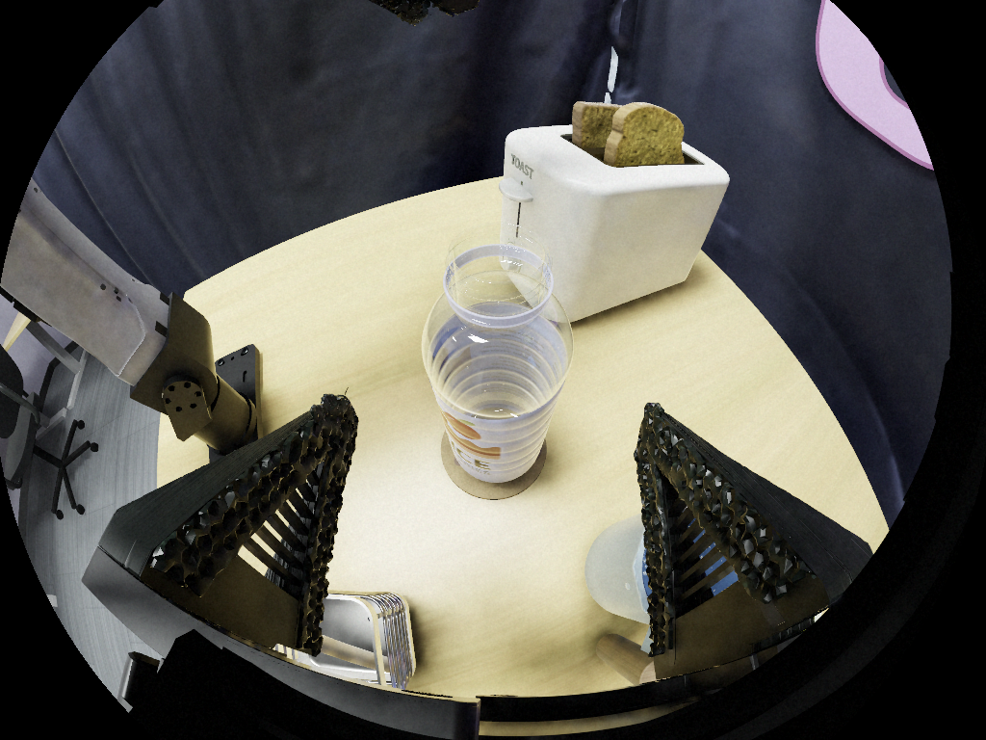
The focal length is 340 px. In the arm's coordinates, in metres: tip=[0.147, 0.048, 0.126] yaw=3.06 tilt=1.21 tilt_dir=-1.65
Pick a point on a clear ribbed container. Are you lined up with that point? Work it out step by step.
Clear ribbed container: pixel (505, 364)
Spot straight below the gripper: (494, 510)
Error right in the image ~ 0.003 m
Error up in the image ~ 0.030 m
Image right, in the arm's axes = (cos(yaw), sin(yaw)) = (cos(3.06), sin(3.06)) = (-0.997, 0.082)
Image up, in the arm's axes = (-sin(yaw), cos(yaw)) = (-0.082, -0.997)
Move = error right * image right + error up * image up = 0.003 * (-0.997, 0.082) + 0.030 * (-0.082, -0.997) = (-0.005, -0.030) m
New position = tip + move = (0.147, 0.048) + (-0.005, -0.030) = (0.142, 0.018) m
Length of the move = sqrt((-0.005)**2 + (-0.030)**2) = 0.030 m
Lined up (within 0.02 m)? 0.030 >= 0.02, so no
